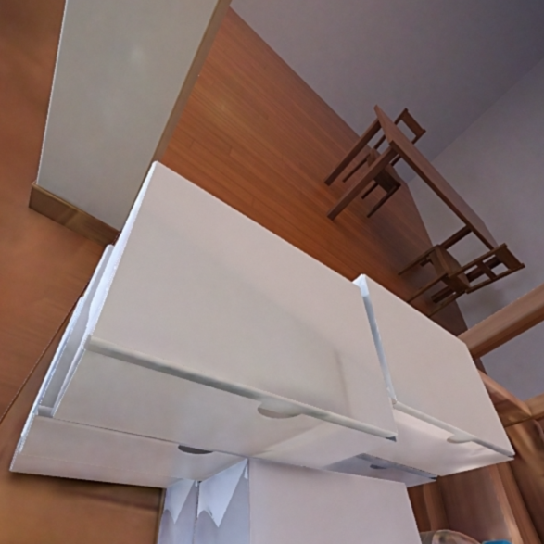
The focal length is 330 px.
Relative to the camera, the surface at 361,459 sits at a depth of 24 cm.
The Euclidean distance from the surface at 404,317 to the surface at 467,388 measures 8 cm.
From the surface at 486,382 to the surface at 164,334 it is 66 cm.
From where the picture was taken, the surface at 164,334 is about 12 cm away.
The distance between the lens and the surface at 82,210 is 130 cm.
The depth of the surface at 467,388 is 26 cm.
